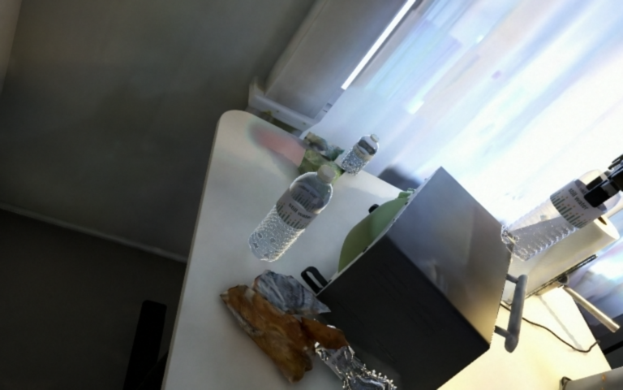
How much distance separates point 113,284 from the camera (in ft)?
4.468

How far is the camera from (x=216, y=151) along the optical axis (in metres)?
0.845

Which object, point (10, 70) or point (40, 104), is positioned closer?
point (10, 70)

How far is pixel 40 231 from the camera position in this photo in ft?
4.400

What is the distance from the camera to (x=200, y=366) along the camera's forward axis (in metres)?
0.554

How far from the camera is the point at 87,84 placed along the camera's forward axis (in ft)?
3.532

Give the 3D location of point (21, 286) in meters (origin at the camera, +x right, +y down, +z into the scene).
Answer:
(-0.790, 0.249, 1.211)

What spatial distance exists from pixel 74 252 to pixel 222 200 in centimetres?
83.7

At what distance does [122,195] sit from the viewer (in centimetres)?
133.9

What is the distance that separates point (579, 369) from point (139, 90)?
1.294 m

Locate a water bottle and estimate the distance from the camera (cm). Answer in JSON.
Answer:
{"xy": [547, 223], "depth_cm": 65.8}

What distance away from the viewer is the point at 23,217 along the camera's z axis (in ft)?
4.387

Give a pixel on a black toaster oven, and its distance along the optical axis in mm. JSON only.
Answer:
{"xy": [440, 257], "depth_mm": 650}

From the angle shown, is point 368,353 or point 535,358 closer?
point 368,353

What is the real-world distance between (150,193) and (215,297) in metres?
0.806

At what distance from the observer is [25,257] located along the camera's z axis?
1266mm

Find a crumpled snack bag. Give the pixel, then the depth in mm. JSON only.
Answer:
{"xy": [265, 315], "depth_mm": 612}

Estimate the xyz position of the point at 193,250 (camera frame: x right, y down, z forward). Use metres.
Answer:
(-0.176, 0.083, 0.663)

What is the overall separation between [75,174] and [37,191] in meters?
0.141

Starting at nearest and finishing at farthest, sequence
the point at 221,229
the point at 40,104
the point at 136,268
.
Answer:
1. the point at 221,229
2. the point at 40,104
3. the point at 136,268
